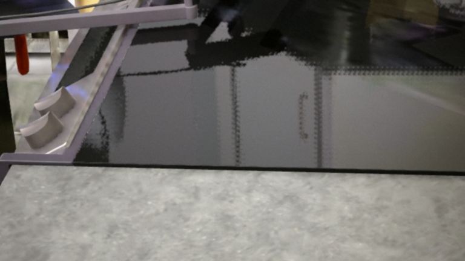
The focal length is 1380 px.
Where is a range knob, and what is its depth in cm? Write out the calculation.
Position in the image: (60, 96)
Opposite edges: (39, 113), (72, 95)
Size in pixels = √((72 - 39)² + (113 - 95)²) = 38 px
Actual size ≈ 5.2 cm
Distance = focal length · actual size / size in pixels = 1380 · 5.2 / 38 = 188.8 cm
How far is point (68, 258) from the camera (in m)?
1.548
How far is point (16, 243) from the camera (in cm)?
158.3
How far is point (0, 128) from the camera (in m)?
2.714
